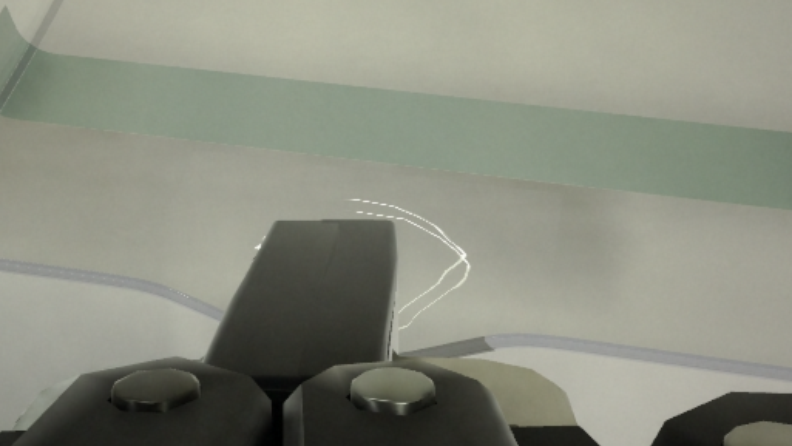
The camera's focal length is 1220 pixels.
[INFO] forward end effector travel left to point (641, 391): 6.3 cm
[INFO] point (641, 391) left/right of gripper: right
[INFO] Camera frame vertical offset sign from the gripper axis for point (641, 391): down
